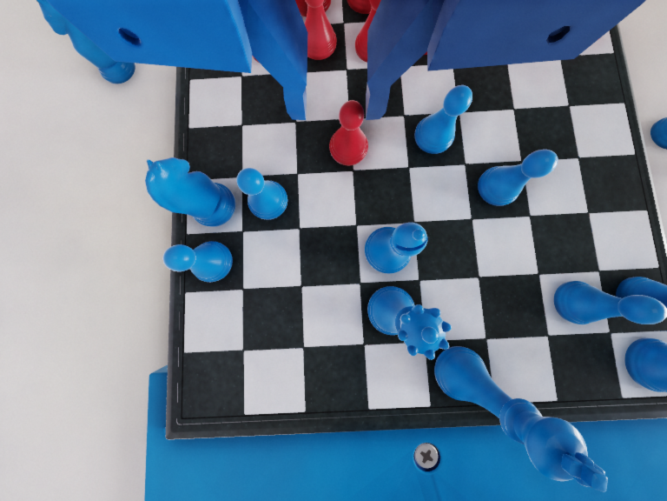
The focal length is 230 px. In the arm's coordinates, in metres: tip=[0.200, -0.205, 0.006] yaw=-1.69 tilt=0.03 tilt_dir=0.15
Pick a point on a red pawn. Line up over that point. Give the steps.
Red pawn: at (344, 152)
Going straight down, the gripper lands at: (319, 143)
Gap right in the picture: about 0.010 m
Gap up in the picture: about -0.007 m
Picture right, in the arm's axes = (cos(yaw), sin(yaw)) = (cos(-1.69), sin(-1.69)) = (-0.119, -0.993)
Picture up, in the arm's axes = (-sin(yaw), cos(yaw)) = (0.993, -0.119)
Move = gap right * picture right + gap up * picture up = 0.010 * (-0.119, -0.993) + (-0.007) * (0.993, -0.119) = (-0.008, -0.009) m
Goal = tip + move = (0.200, -0.205) + (-0.008, -0.009) = (0.192, -0.214) m
Distance to move = sqrt((-0.008)^2 + (-0.009)^2) = 0.012 m
Already lined up (within 0.02 m)? 0.012 < 0.02, so yes
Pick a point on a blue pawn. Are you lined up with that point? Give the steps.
Blue pawn: at (501, 186)
Going straight down, the gripper lands at: (319, 143)
Gap right in the picture: about 0.065 m
Gap up in the picture: about -0.018 m
Picture right, in the arm's axes = (cos(yaw), sin(yaw)) = (cos(-1.69), sin(-1.69)) = (-0.119, -0.993)
Picture up, in the arm's axes = (-sin(yaw), cos(yaw)) = (0.993, -0.119)
Move = gap right * picture right + gap up * picture up = 0.065 * (-0.119, -0.993) + (-0.018) * (0.993, -0.119) = (-0.026, -0.062) m
Goal = tip + move = (0.200, -0.205) + (-0.026, -0.062) = (0.174, -0.267) m
Distance to move = sqrt((-0.026)^2 + (-0.062)^2) = 0.067 m
Lined up (within 0.02 m)? 0.067 >= 0.02, so no
